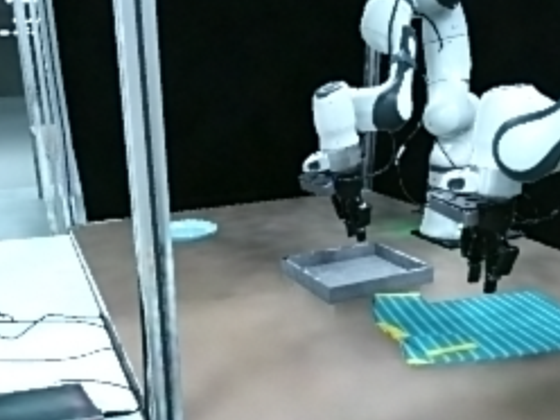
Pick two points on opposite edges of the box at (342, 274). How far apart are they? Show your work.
Actual size: about 30.7 cm
Endpoints: (298, 282), (419, 261)
Apparent size = sqrt((419 - 298)^2 + (282 - 261)^2) = 123 px
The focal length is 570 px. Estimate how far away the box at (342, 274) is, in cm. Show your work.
Distance from the camera = focal length * actual size / apparent size = 570 * 30.7 / 123 = 142.3 cm
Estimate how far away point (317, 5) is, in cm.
203.3
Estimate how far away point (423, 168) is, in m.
1.977
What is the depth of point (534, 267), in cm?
140.5
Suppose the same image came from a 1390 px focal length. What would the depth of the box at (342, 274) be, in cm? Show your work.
Distance from the camera = focal length * actual size / apparent size = 1390 * 30.7 / 123 = 346.9 cm
